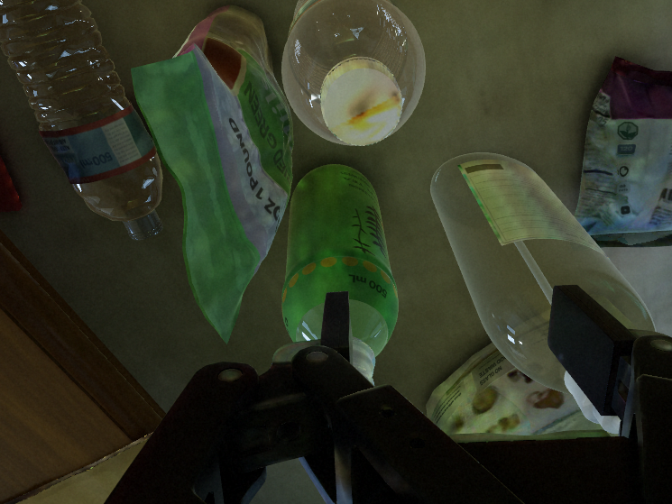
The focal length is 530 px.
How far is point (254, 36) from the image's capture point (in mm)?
304

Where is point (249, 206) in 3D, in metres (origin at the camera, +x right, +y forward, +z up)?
(-0.038, 0.237, 0.020)

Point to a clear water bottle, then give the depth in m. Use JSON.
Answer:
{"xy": [94, 121], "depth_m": 0.334}

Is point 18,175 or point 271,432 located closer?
point 271,432

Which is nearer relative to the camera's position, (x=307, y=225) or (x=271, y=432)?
(x=271, y=432)

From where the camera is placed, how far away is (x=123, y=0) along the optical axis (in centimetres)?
34.1

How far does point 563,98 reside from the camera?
0.385 meters

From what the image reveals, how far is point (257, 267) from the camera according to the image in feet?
0.831

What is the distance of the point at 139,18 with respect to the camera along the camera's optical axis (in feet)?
1.139

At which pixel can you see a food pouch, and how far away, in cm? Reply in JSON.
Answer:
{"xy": [231, 162], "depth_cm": 22.6}

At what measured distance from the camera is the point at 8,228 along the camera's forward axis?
425 mm

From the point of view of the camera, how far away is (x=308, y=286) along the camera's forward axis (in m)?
0.278

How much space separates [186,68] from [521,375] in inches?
14.72

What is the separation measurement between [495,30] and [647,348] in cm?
30.1

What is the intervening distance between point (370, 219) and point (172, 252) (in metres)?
0.189

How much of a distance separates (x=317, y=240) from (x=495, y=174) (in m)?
0.139

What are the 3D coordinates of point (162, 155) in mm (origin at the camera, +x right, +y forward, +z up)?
(-59, 183, 33)

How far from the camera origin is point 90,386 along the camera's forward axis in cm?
31.0
